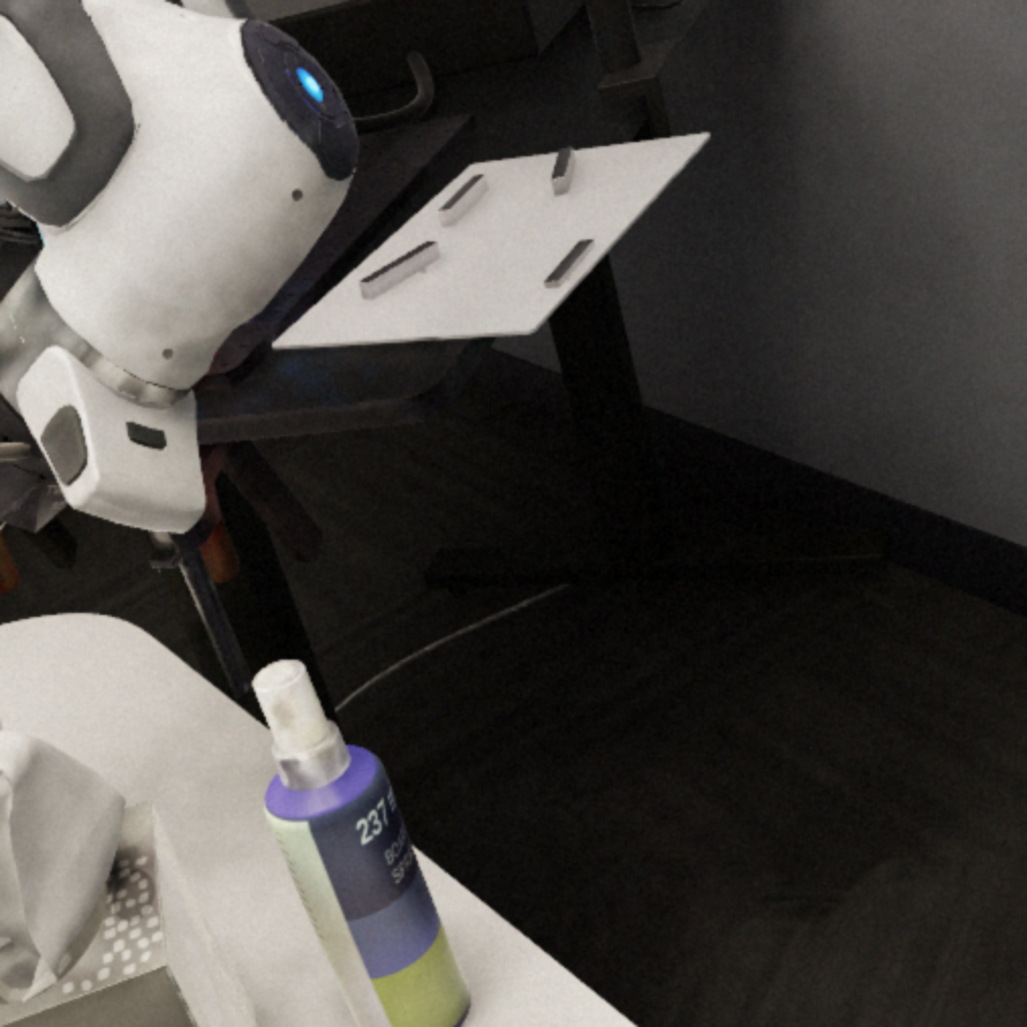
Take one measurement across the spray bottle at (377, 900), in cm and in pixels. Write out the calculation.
Actual size: about 5.1 cm
Endpoints: (312, 927), (425, 882)
Size in pixels = sqrt((425 - 312)^2 + (927 - 882)^2) = 122 px
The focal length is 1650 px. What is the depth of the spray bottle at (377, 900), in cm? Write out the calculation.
Depth = focal length * actual size / size in pixels = 1650 * 5.1 / 122 = 69.0 cm
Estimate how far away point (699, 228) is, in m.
2.15
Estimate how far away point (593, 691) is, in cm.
209.8
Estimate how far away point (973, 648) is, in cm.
193.0
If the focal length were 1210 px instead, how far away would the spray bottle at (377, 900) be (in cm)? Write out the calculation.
Depth = focal length * actual size / size in pixels = 1210 * 5.1 / 122 = 50.6 cm
